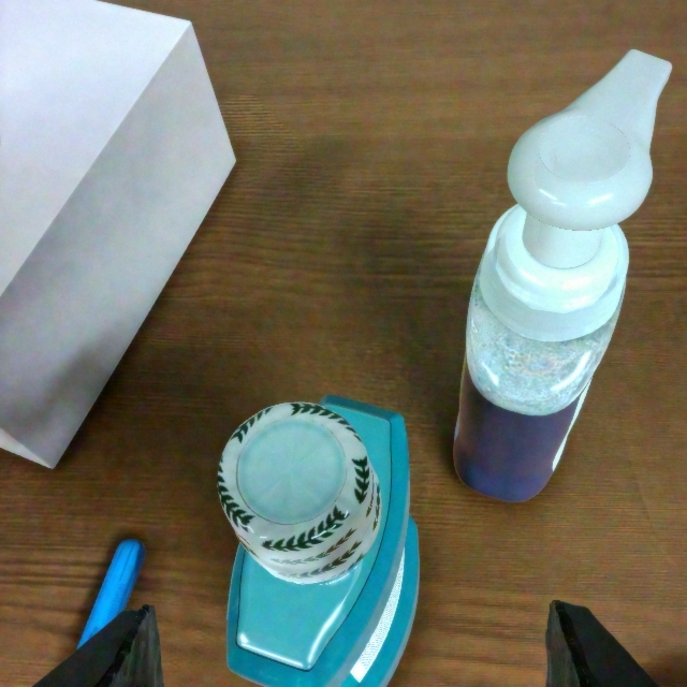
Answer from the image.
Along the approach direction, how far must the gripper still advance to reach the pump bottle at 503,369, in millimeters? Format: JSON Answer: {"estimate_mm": 144}
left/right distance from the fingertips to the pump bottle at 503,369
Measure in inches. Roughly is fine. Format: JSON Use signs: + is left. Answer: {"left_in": -2}
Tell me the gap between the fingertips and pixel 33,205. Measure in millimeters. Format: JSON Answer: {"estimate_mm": 253}
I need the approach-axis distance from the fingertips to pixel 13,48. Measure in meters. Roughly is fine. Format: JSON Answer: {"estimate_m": 0.29}
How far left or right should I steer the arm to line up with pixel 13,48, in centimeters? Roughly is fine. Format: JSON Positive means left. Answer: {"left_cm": 16}
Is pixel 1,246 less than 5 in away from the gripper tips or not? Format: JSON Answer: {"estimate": false}
